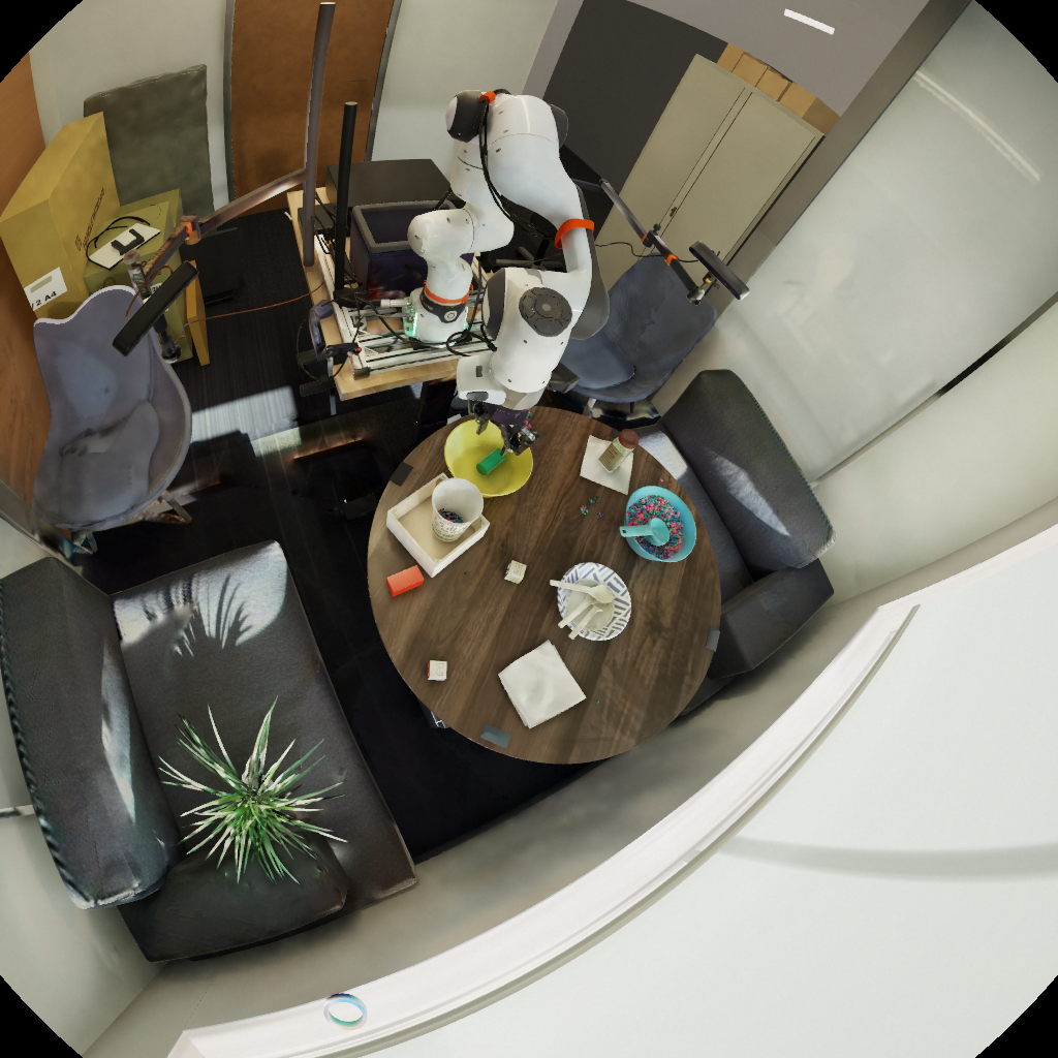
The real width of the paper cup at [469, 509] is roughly 0.086 m.
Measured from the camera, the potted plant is 0.976 m away.
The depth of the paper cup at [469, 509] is 0.861 m.
